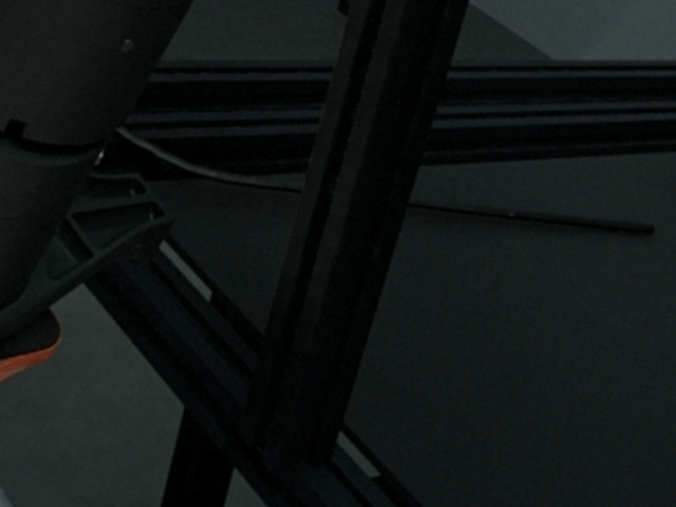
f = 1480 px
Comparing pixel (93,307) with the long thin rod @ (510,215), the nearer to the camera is the long thin rod @ (510,215).
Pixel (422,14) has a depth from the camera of 53.2 cm.
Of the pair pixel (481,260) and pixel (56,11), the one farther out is pixel (481,260).
